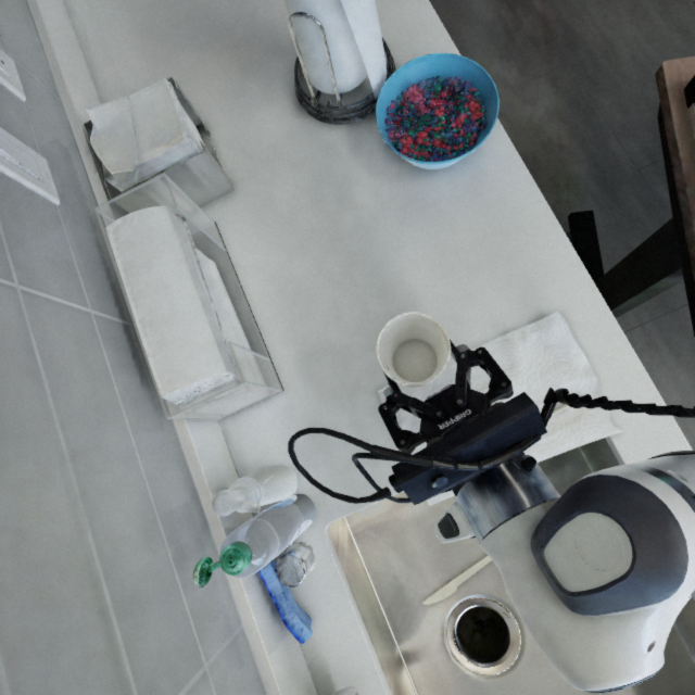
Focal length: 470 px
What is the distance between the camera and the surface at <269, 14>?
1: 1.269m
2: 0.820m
2: 0.820m
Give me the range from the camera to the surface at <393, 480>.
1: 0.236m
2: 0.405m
2: 0.405m
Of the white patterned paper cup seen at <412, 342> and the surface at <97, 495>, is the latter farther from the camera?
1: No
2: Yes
1: No
